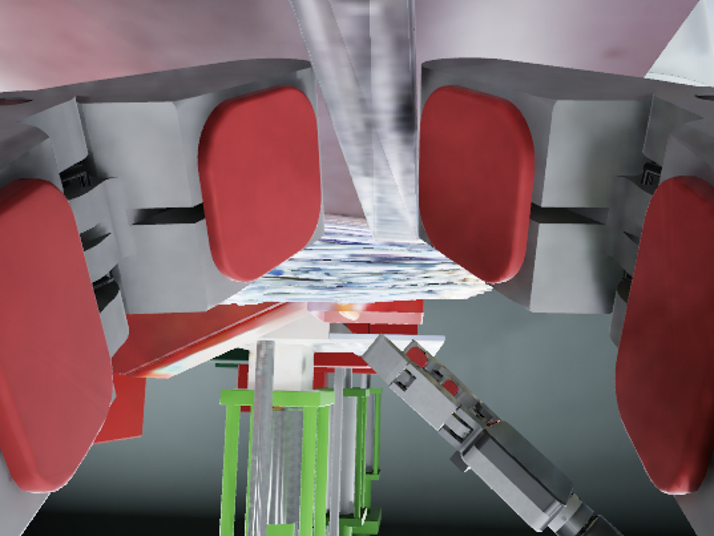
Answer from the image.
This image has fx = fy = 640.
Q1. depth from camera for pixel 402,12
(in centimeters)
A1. 9.6 cm

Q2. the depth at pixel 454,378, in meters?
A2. 0.805 m

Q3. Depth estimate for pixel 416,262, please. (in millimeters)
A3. 421 mm

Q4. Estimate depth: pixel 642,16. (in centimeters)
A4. 15.3 cm

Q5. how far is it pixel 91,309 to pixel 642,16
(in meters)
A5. 0.142 m

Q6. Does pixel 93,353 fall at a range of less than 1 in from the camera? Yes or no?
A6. no

